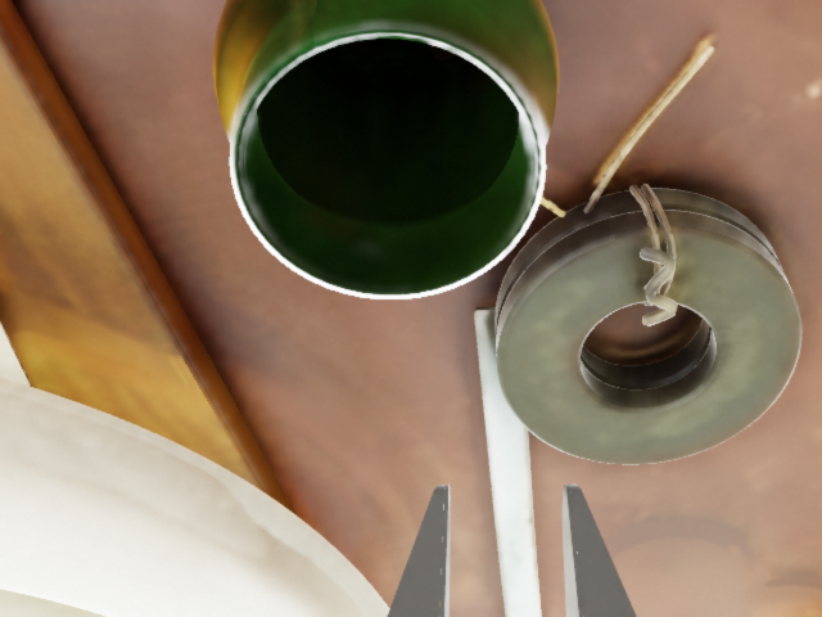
Prompt: Would the dark stacked rings @ (559,284) remain out ahead of the end effector after it moves 3.7 cm forward?
A) No
B) Yes
Response: B) Yes

Prompt: Give me the depth of point (606,286).
A) 14.2 cm
B) 20.6 cm
C) 9.8 cm
D) 29.8 cm
Response: B) 20.6 cm

Prompt: Figure out the distance from the fingertips to point (416,348).
A) 12.9 cm
B) 7.3 cm
Response: A) 12.9 cm

Prompt: How far to the left or right of where the gripper is pointing is point (606,286)?
A) right 2.4 cm
B) left 2.4 cm
Response: A) right 2.4 cm

Prompt: How distant is point (586,174) from the gripper fingertips?
A) 11.2 cm
B) 23.6 cm
Response: A) 11.2 cm

